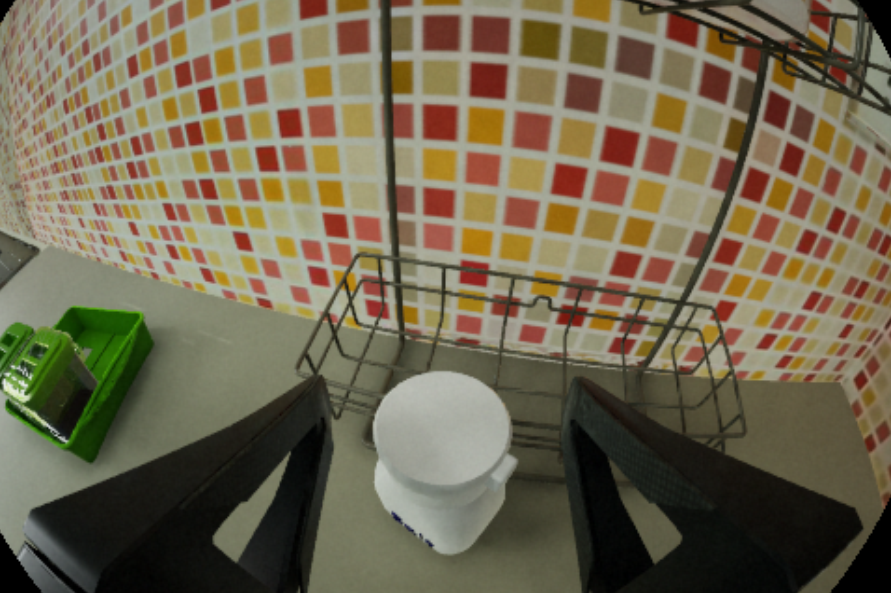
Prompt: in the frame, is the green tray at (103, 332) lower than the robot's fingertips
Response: no

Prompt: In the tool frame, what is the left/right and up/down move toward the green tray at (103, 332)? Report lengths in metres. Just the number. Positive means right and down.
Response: -0.390, 0.103

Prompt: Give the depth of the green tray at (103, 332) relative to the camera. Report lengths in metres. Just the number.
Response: 0.268

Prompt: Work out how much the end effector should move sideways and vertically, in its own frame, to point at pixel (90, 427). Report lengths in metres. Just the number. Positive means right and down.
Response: -0.285, 0.111

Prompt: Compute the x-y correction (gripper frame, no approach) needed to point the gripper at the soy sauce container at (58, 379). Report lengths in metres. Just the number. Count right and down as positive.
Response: -0.282, 0.058

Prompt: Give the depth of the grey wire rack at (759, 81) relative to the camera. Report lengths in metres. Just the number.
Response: 0.103

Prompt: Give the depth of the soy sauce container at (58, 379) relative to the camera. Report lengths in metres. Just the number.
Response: 0.138

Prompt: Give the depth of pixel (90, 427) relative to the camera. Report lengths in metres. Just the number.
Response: 0.163

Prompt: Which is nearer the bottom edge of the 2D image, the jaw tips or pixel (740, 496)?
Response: pixel (740, 496)

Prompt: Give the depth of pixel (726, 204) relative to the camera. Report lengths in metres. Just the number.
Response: 0.150

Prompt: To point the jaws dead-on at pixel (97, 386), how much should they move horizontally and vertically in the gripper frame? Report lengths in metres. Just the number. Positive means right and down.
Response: -0.283, 0.089

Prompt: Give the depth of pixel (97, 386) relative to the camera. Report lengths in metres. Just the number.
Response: 0.180

